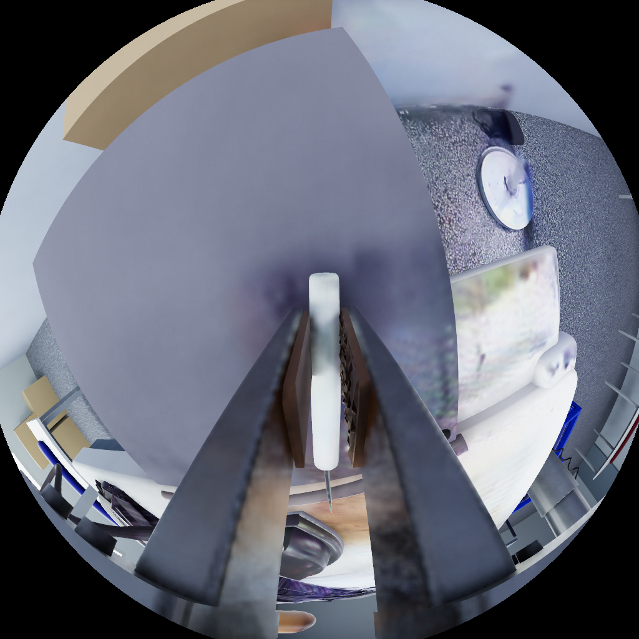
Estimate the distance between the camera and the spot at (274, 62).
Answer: Approximately 62mm
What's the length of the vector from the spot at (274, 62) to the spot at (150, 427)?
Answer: Approximately 254mm
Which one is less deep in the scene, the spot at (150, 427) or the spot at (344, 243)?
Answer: The spot at (344, 243)
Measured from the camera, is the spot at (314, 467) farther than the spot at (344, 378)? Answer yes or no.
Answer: Yes
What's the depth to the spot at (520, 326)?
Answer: Approximately 118mm
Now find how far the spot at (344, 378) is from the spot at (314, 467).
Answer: Approximately 112mm
